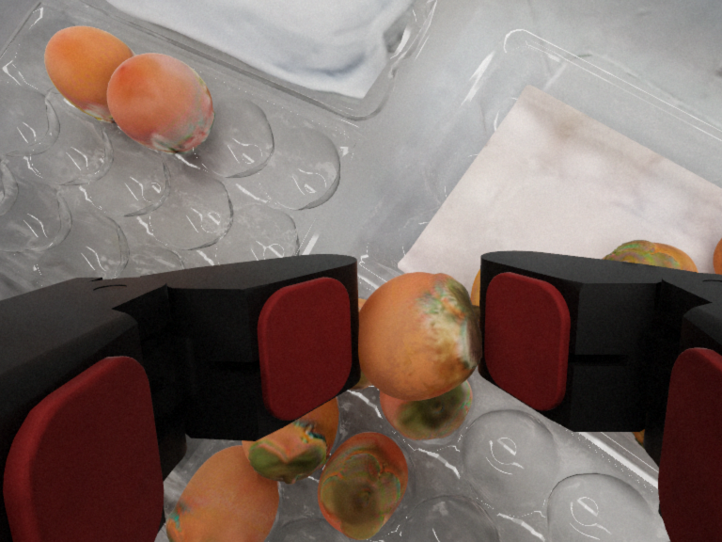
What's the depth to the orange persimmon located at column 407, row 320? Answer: 12.3 cm
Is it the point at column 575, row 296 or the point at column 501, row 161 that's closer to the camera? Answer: the point at column 575, row 296
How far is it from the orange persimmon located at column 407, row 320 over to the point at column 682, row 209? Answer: 18.1 cm
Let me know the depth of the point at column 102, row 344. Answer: 6.9 cm
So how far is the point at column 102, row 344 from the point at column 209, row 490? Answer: 14.8 cm
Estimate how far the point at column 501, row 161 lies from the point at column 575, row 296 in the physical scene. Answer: 15.5 cm
